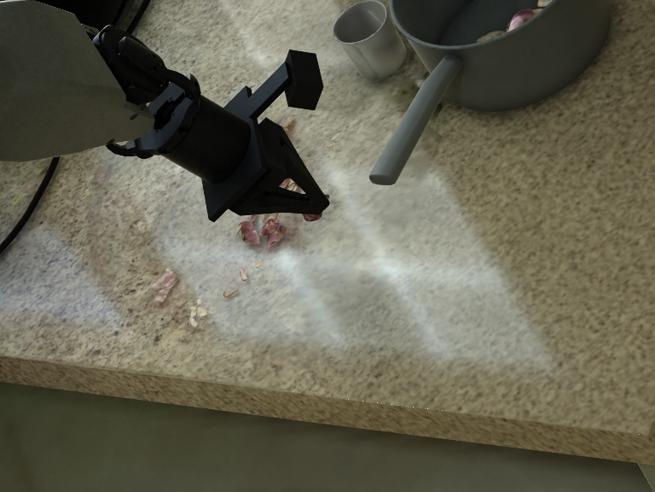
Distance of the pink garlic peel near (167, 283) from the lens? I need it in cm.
264 cm.
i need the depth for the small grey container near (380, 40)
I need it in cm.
267 cm.
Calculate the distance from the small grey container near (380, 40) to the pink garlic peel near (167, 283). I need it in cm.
27 cm.
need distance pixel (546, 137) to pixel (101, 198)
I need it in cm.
42 cm.
